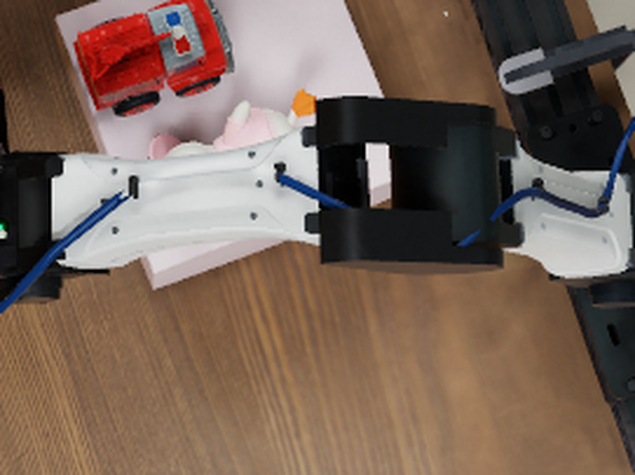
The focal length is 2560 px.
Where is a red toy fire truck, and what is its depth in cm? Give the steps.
Location: (183, 50)
Edges: (84, 79), (226, 32)
Size in the image = √((226 − 84)² + (79 − 32)²) = 150 px
Actual size ≈ 9.9 cm
Distance from the camera = focal length × actual size ÷ size in the image = 2560 × 9.9 ÷ 150 = 169.0 cm
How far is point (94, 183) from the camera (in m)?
1.454
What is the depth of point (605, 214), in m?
1.572
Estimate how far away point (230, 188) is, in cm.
140.8
